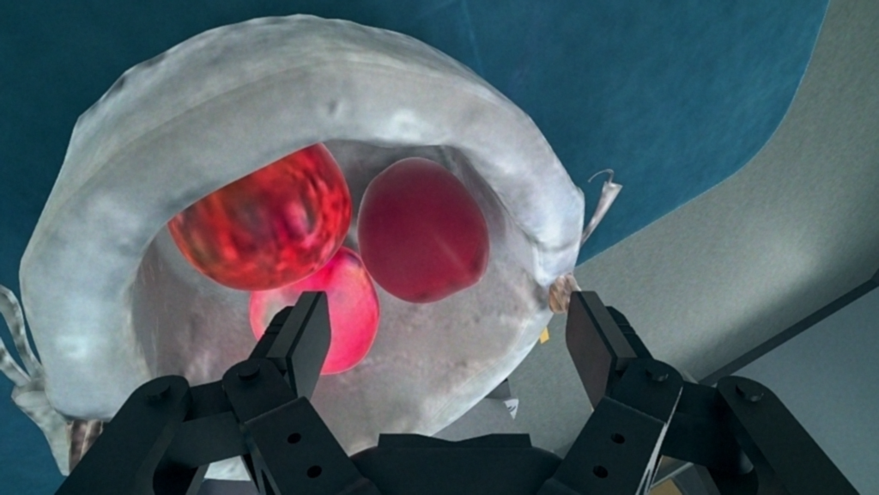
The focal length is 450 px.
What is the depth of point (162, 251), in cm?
23.5
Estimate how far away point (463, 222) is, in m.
0.210
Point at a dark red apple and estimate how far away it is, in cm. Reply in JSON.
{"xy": [402, 208], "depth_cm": 20.8}
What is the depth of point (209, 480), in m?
0.605
